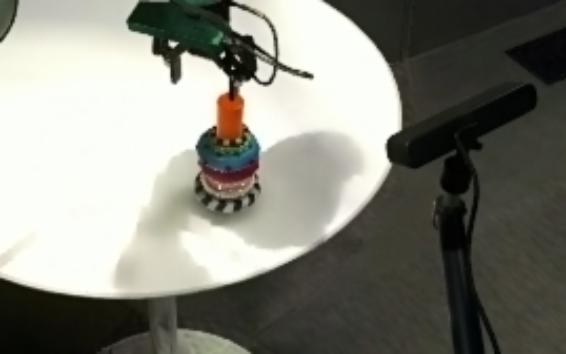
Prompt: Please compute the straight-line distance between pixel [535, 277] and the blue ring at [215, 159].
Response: approximately 1.68 metres

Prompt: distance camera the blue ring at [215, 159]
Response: approximately 1.48 metres

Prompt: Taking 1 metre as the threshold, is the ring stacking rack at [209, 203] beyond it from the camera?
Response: yes

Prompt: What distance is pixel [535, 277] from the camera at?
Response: approximately 2.91 metres

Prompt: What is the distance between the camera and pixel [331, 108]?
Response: approximately 1.75 metres

